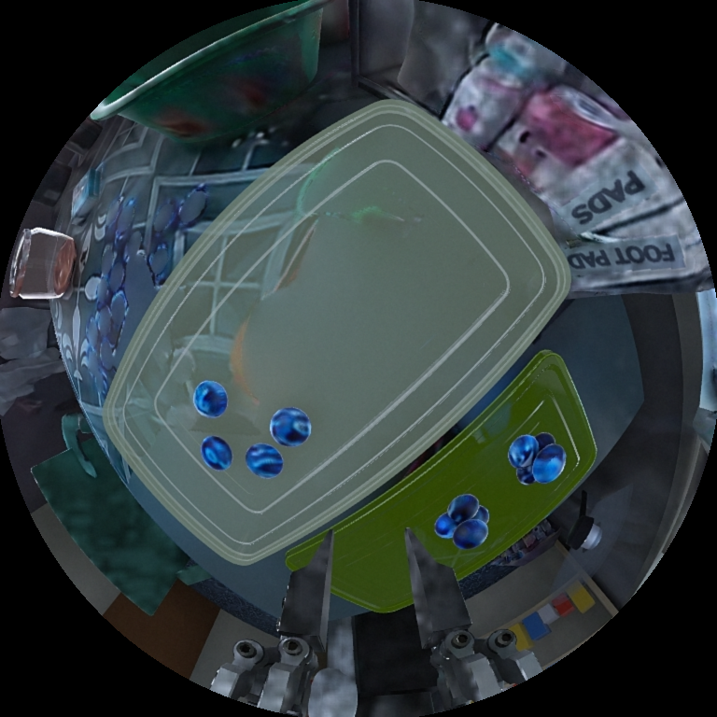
Input: In the direction the gripper is pointing, how far off is the blue ball at (291, 428)? Answer in mm. Tell me briefly.
Output: 53 mm or so.
Input: Test item: indicate whether the blue ball at (291, 428) is located left or right of the gripper. Tell me briefly.
Output: My answer: left.
Input: How much more must the gripper move forward for its fingers to be level with point (301, 437)? Answer in mm. Tell me briefly.
Output: Approximately 56 mm.
